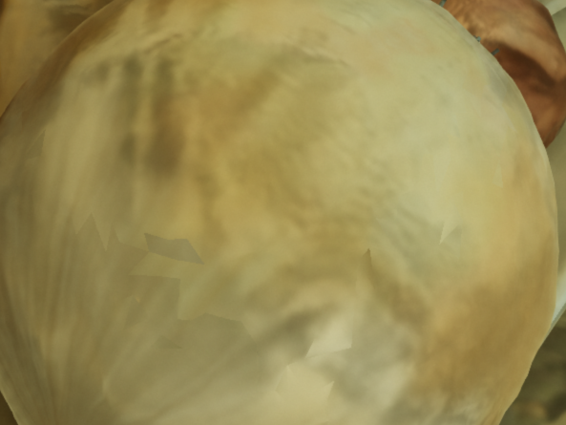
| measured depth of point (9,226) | 0.298 m |
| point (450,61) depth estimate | 0.301 m |
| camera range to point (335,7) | 0.298 m |
